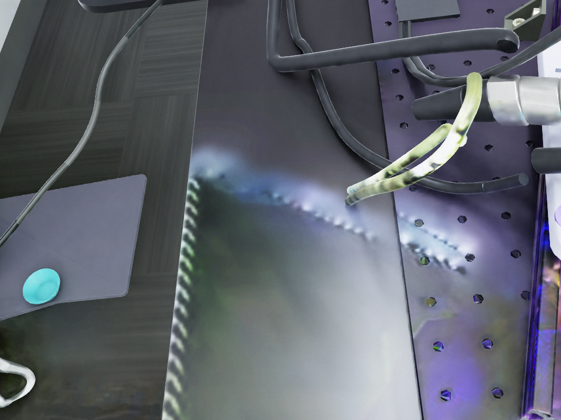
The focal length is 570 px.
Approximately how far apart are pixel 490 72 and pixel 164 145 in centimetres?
144.6

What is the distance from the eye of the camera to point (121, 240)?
149.7 cm

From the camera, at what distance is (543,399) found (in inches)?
9.98

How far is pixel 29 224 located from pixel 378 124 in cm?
140.4

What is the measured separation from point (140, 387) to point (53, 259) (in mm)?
442

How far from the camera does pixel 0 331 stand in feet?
4.683

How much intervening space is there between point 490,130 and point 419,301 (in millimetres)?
130

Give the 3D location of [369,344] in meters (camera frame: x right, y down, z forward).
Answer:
(0.050, 0.075, 0.316)

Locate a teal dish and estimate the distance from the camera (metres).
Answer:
(40, 291), 1.449 metres

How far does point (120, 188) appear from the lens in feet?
5.210

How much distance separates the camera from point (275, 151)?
39.8cm

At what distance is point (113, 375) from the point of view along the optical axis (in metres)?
1.319

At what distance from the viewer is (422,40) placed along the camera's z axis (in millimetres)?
328

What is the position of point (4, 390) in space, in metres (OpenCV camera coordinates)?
(-0.651, 0.427, 1.342)

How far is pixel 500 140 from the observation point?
0.361 m

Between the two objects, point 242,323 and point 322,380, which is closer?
point 322,380

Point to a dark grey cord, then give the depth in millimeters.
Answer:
(364, 150), 369 millimeters

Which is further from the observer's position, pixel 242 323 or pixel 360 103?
pixel 360 103

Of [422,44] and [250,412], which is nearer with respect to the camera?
[250,412]
